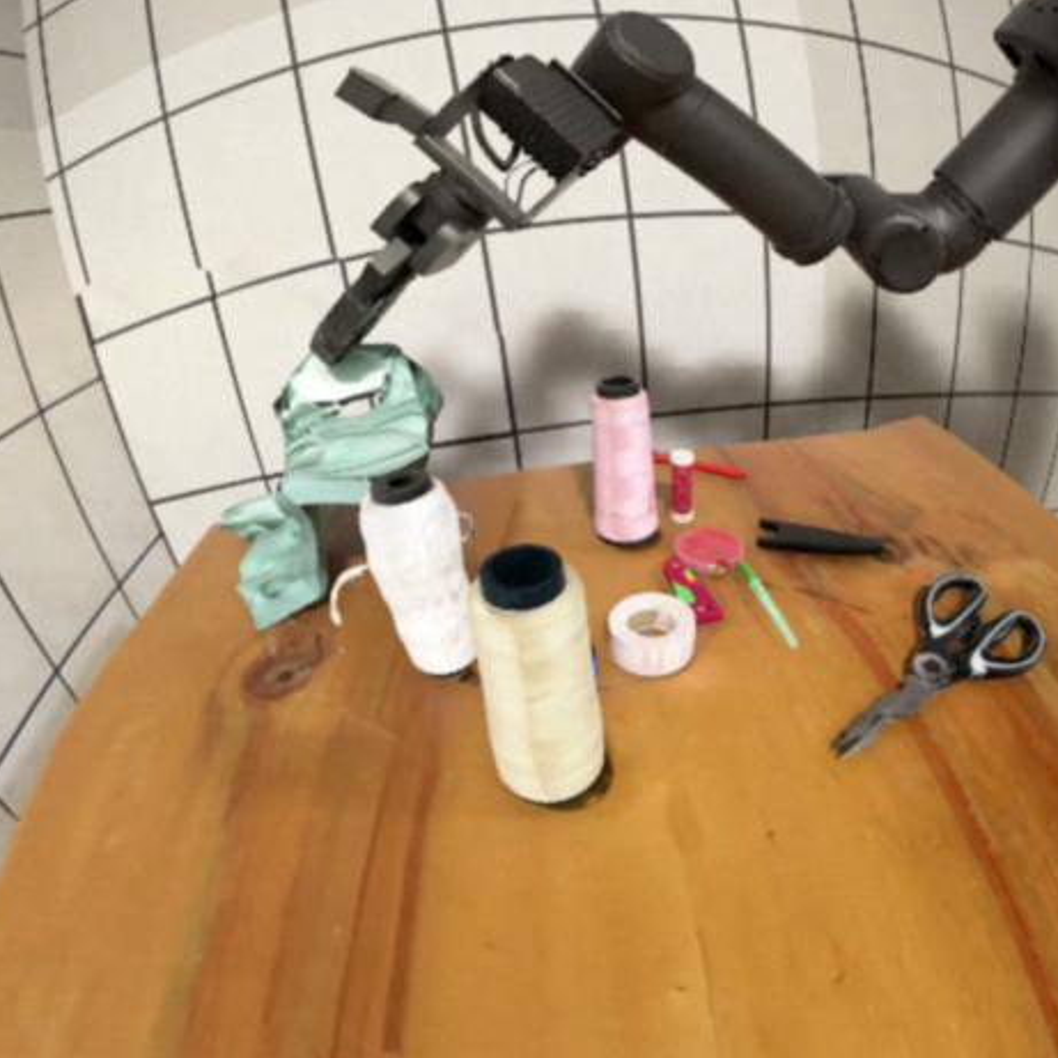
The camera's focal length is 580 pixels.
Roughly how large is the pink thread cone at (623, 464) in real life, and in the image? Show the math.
True span: about 13.4 cm
Edge pixels: (620, 376), (627, 548)
Span in the image = sqrt((627 - 620)^2 + (548 - 376)^2) = 172 px
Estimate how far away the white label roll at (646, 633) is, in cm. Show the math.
True span: about 5.2 cm
Edge pixels: (608, 633), (695, 633)
Span in the image = 695 - 608 = 87 px
Depth = focal length * true span / span in the image = 580 * 5.2 / 87 = 34.7 cm
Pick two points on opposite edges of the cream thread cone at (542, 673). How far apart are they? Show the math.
True span: about 4.6 cm
Edge pixels: (482, 684), (591, 665)
Span in the image = sqrt((591 - 482)^2 + (684 - 665)^2) = 111 px
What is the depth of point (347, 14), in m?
0.529
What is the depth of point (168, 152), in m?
0.619
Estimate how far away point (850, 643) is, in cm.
32.0
